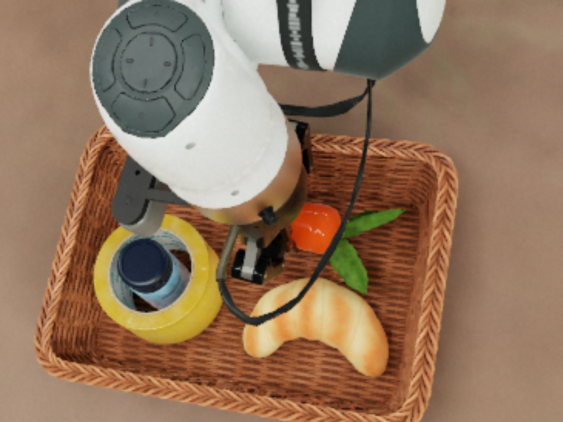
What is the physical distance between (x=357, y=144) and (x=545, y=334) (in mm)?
224

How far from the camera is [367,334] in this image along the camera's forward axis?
742mm

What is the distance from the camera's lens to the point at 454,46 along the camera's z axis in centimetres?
85.9

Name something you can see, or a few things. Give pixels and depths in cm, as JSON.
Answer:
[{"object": "orange carrot", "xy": [346, 268], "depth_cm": 75.3}]

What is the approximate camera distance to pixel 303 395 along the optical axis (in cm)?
75.3

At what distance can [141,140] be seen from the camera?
1.499 ft

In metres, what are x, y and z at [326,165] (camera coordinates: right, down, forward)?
(0.039, -0.041, 0.796)

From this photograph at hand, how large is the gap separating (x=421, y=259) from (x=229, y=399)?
0.205m

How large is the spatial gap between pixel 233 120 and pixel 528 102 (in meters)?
0.438

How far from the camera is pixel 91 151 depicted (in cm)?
81.2

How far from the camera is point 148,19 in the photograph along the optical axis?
449 mm

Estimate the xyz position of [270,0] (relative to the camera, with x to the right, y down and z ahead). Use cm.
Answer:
(-0.6, -11.5, 48.7)

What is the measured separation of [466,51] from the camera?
85.5 cm

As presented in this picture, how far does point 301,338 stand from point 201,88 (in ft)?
1.269

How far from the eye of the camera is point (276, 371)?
775 mm
